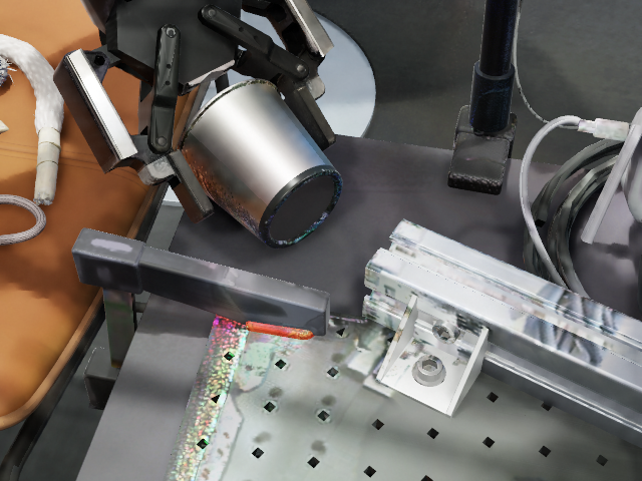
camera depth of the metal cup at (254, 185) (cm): 55.5
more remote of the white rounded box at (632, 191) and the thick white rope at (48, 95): thick white rope
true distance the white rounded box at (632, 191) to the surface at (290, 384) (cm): 18.8
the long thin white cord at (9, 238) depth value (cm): 66.1
